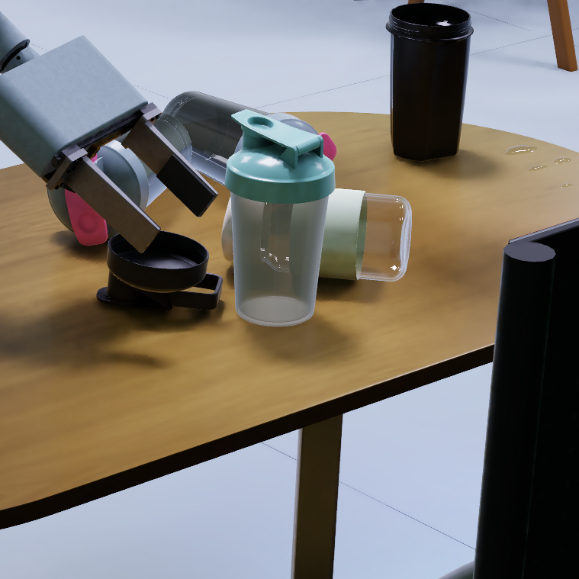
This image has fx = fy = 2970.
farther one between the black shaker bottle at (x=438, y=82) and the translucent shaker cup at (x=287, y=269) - the black shaker bottle
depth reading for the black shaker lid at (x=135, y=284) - 2.55 meters
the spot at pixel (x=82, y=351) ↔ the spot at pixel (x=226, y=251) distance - 0.21 meters
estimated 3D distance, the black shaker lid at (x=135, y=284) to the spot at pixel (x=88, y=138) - 0.14 meters
